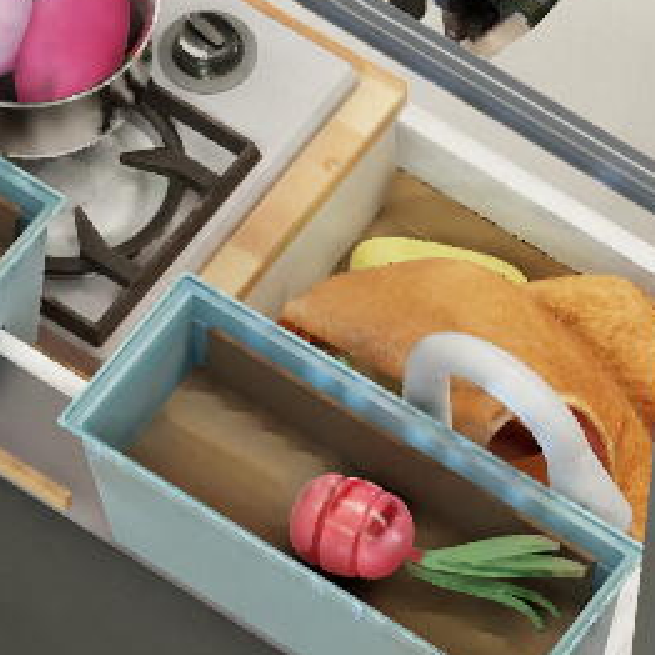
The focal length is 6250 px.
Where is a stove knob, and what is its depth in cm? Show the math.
Position in the image: (193, 46)
Edges: (180, 27), (235, 67)
Size in pixels = √((235 − 180)² + (67 − 27)²) = 68 px
Physical size ≈ 3.4 cm
Depth = focal length × physical size ÷ size in pixels = 6250 × 3.4 ÷ 68 = 312.5 cm
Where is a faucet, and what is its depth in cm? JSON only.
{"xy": [568, 476], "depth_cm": 284.3}
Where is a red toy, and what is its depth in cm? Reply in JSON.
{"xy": [323, 531], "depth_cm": 284.9}
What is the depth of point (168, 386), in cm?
293.2
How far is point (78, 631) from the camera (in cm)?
317.5
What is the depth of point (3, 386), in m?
2.989
